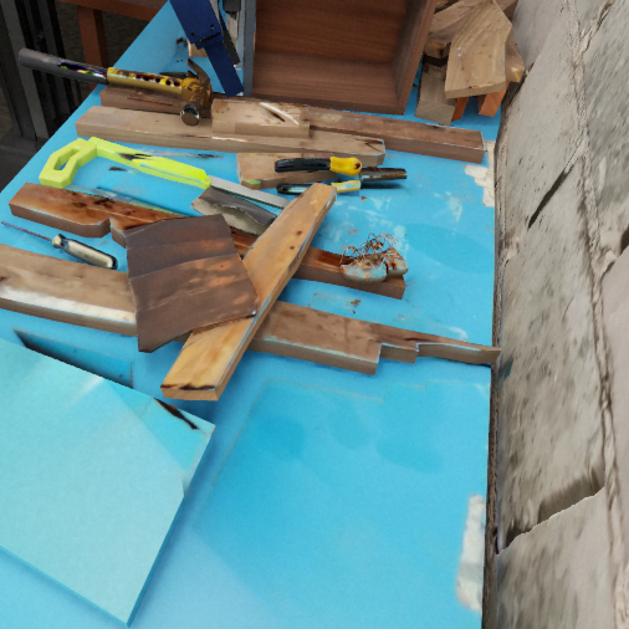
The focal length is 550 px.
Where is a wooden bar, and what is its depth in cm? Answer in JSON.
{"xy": [86, 220], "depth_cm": 72.9}
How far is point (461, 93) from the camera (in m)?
0.942
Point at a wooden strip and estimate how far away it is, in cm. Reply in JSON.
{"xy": [72, 287], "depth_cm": 65.9}
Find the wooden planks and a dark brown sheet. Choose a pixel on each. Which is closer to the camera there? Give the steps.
Wooden planks: pixel (113, 124), depth ~ 86.0 cm
Dark brown sheet: pixel (188, 275), depth ~ 65.2 cm
Depths: 65.2 < 86.0
Answer: dark brown sheet
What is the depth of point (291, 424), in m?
0.593
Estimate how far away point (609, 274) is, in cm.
49.2
